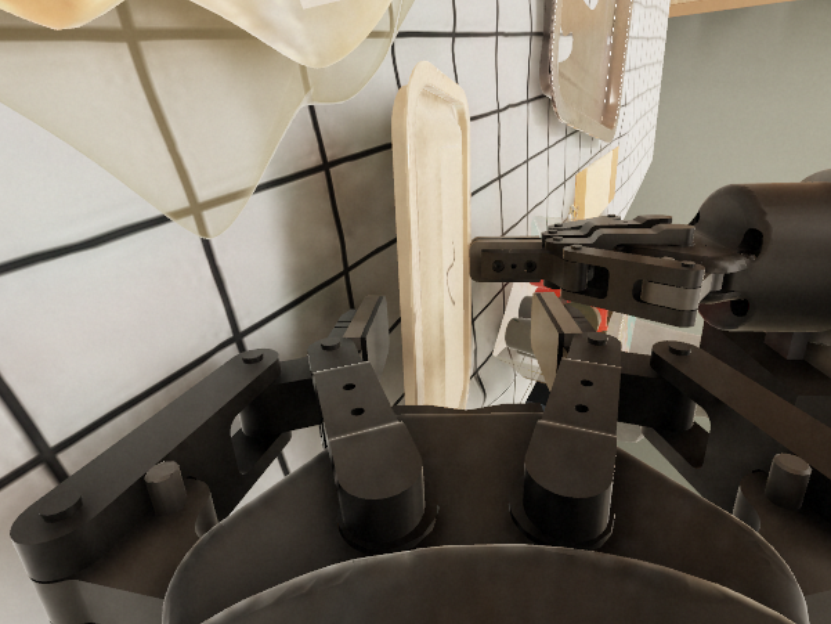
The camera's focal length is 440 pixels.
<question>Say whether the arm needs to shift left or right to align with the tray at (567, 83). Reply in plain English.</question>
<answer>With respect to the fingers, the tray at (567, 83) is located on the right.</answer>
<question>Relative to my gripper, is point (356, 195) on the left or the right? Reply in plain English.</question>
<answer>For alignment with point (356, 195), the direction of travel is left.</answer>
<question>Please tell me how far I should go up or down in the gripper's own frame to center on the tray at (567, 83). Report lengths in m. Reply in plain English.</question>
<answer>In the tool frame, the tray at (567, 83)'s up/down displacement from the approach line is 0.101 m up.</answer>
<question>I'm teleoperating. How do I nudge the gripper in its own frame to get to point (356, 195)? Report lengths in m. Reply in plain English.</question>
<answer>Measured from the fingertips in the gripper's own frame, point (356, 195) lies 0.038 m left, 0.042 m up and 0.017 m forward.</answer>
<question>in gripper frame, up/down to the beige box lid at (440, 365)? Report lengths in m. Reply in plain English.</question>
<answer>Aligning the fingers with the beige box lid at (440, 365), as seen in the wrist camera, takes a vertical move of 0.021 m down.</answer>
